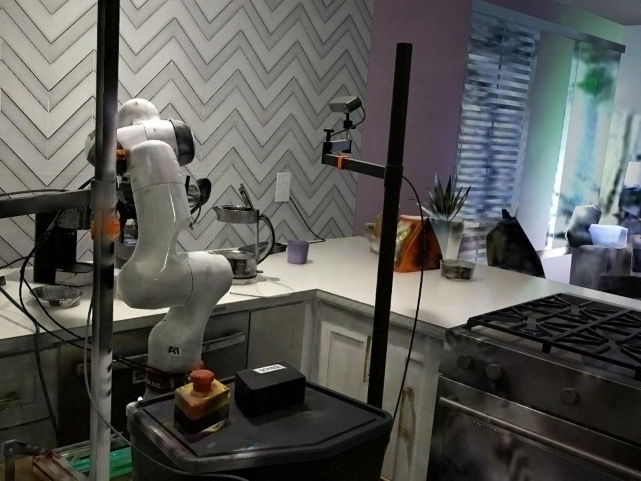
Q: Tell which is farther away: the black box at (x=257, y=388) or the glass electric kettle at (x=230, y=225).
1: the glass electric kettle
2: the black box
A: 1
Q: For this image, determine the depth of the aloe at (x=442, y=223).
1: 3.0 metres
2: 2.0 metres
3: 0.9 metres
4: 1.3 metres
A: 1
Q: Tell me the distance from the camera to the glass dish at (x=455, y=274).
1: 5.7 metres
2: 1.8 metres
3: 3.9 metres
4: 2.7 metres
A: 4
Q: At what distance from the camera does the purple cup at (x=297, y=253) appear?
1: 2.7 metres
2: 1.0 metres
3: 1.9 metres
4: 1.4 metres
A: 1
